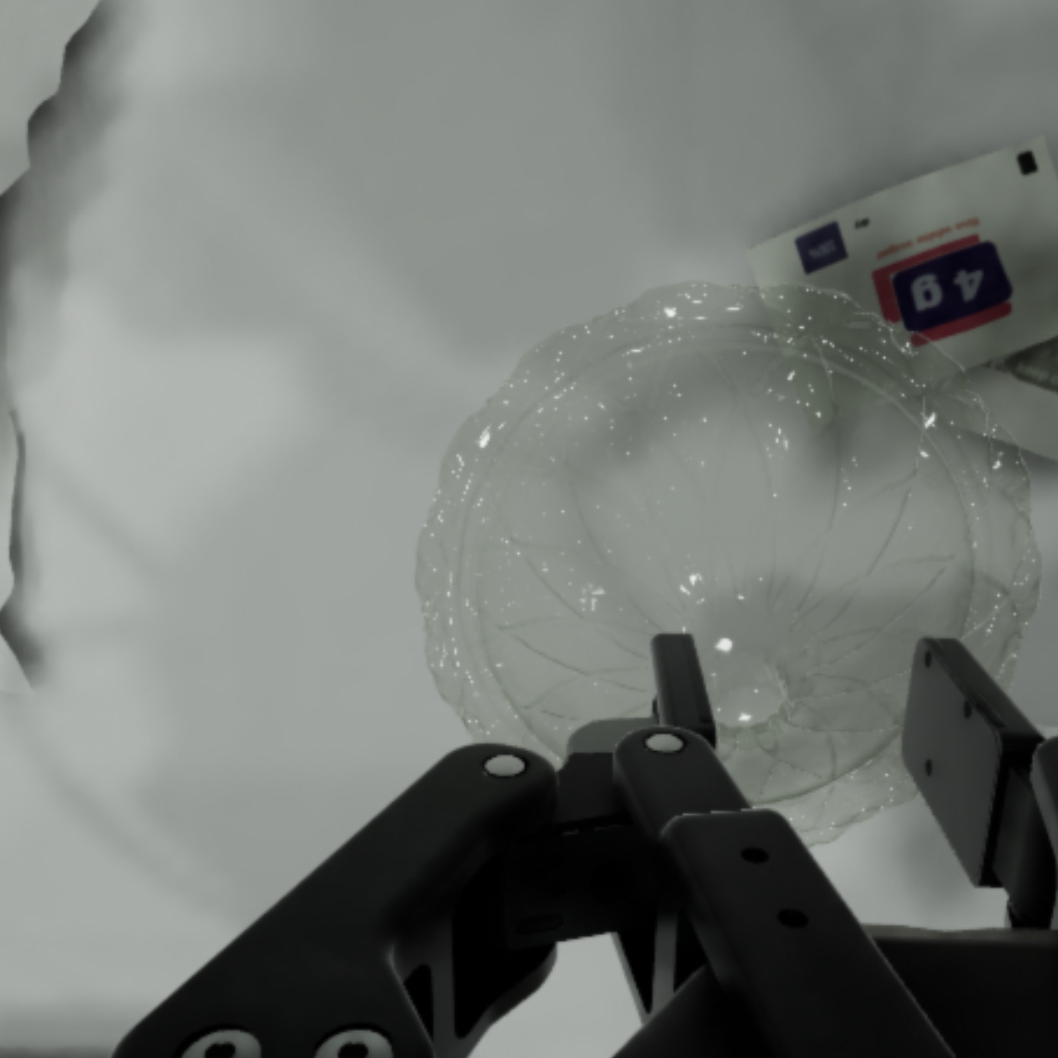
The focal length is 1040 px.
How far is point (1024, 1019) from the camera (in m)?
0.082
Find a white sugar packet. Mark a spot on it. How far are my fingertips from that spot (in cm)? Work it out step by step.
Where the fingertips would meet: at (797, 687), depth ≈ 16.7 cm
White sugar packet: at (972, 243), depth ≈ 18.9 cm
Ahead = object depth − fingertip depth = 18.9 − 16.7 = 2.2 cm
Right of the fingertips ≈ 3.7 cm
Down from the fingertips ≈ -7.9 cm
Total distance = √(ahead² + right² + down²) = √(2.2² + 3.7² + (-7.9)²) = 9.0 cm
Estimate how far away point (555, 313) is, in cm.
20.6
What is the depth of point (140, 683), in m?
0.241
